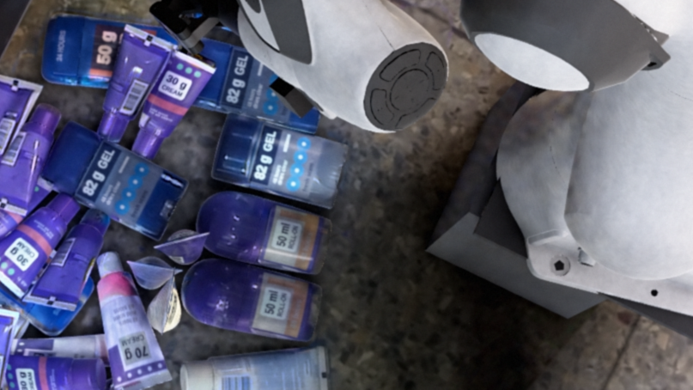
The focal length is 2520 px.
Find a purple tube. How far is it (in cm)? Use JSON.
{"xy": [174, 91], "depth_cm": 218.7}
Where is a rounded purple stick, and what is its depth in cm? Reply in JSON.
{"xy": [288, 318], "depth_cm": 216.6}
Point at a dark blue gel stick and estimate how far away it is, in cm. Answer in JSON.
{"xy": [116, 180], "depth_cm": 218.1}
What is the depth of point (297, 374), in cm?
218.2
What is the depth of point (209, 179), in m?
2.22
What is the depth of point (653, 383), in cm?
222.7
